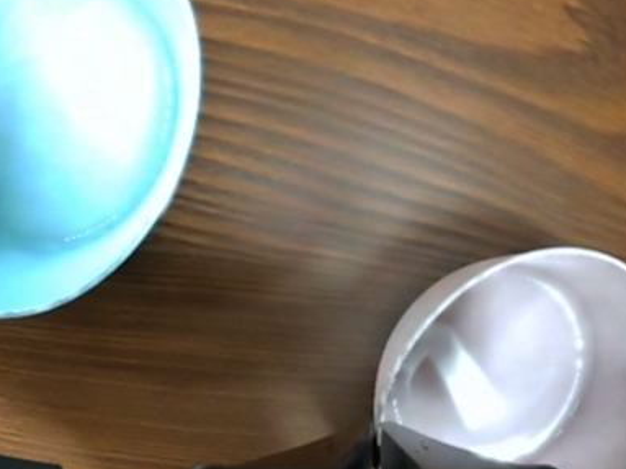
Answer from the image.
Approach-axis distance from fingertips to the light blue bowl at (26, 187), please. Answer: 0.7 cm
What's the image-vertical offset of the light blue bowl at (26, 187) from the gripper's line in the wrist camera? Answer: Up: 8.3 cm
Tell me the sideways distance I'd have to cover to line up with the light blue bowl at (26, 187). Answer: Left: 12.3 cm
